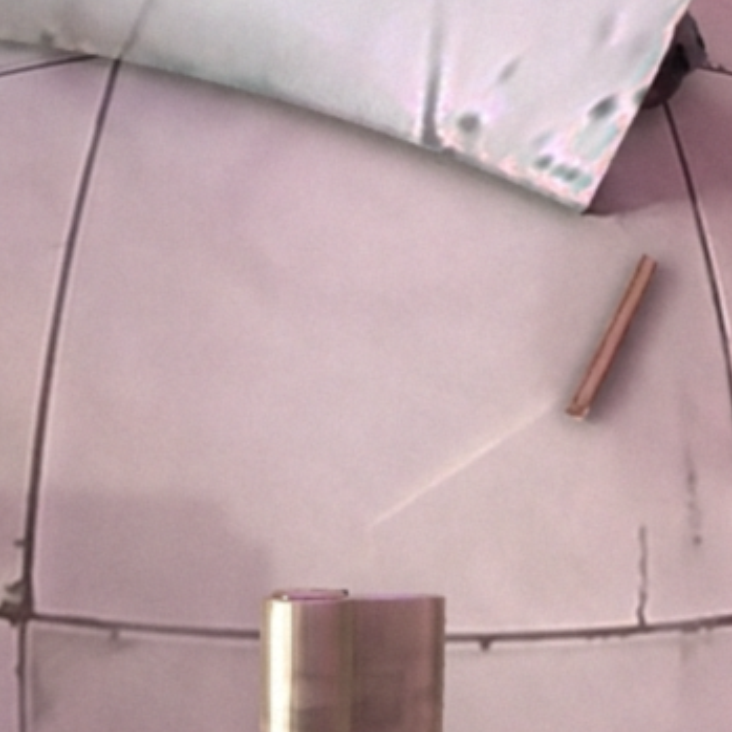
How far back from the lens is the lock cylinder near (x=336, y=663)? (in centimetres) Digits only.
9.8

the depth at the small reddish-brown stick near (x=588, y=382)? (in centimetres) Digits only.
24.7

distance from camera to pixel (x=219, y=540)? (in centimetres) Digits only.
23.5

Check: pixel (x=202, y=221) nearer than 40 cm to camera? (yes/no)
yes

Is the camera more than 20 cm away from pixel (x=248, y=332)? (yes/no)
yes

